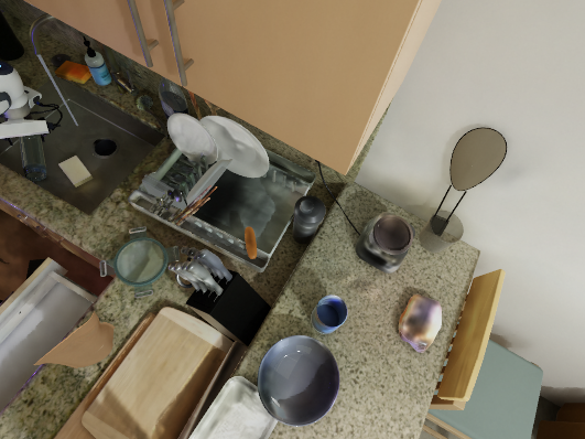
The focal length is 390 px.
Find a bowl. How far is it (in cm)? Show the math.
Position in the image: (314, 378)
Edge pixels: (256, 381), (339, 381)
Size in the image = 339 - 256 = 83 px
True size ~ 20.8 cm
Distance = focal length * true size / size in the image = 390 * 20.8 / 83 = 97.7 cm
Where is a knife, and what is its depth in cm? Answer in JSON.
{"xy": [203, 275], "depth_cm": 95.1}
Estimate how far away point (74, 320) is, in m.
1.231
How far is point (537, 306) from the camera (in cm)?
142.0
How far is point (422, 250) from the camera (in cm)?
127.4
